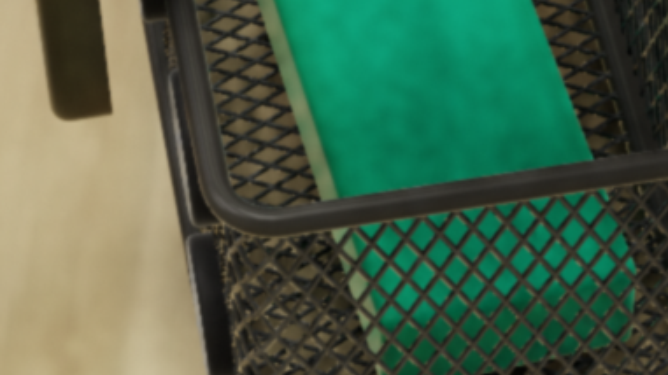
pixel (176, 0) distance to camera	35.0 cm
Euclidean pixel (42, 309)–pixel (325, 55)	4.4 cm
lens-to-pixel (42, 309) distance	40.2 cm
